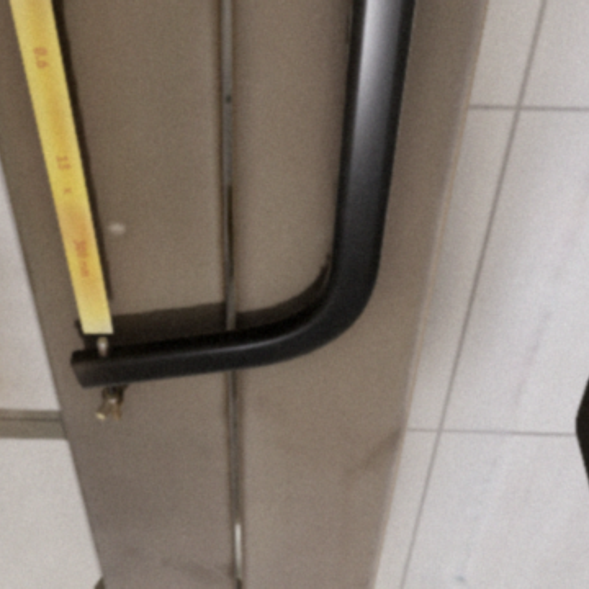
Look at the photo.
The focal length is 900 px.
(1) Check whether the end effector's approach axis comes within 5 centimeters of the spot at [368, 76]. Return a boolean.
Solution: False
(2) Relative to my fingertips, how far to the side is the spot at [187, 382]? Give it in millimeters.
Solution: Left 37 millimeters.
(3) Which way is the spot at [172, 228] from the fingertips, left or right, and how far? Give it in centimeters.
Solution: Left 3.7 centimeters.
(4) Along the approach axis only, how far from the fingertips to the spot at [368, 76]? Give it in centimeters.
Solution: Roughly 21.8 centimeters.
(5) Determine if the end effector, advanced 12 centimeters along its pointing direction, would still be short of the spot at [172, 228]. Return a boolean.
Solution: True
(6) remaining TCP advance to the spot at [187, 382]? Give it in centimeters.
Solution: Roughly 26.1 centimeters.
